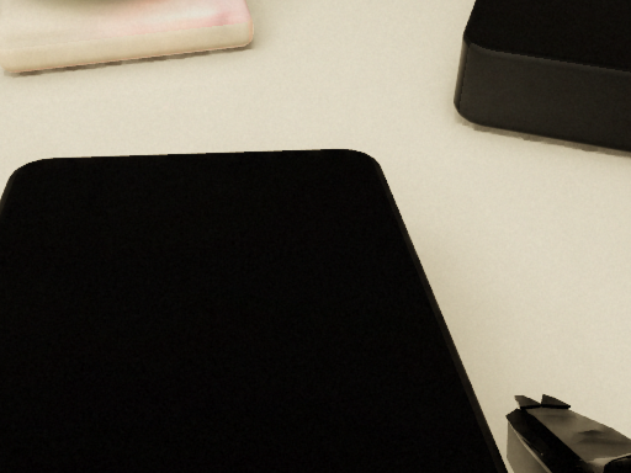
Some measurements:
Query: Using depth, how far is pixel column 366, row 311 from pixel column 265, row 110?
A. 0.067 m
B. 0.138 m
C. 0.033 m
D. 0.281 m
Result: B.
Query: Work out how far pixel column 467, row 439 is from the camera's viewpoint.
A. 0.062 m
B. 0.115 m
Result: B.
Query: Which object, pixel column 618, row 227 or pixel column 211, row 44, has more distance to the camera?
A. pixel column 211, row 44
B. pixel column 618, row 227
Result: A.
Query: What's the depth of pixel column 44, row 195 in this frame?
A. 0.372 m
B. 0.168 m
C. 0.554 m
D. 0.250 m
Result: B.
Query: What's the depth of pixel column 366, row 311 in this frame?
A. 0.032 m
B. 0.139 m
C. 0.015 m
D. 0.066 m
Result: B.
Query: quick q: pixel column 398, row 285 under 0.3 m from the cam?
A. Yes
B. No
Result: A.
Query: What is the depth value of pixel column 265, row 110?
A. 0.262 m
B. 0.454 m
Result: A.
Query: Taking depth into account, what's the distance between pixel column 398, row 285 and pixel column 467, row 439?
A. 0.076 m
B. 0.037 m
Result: B.
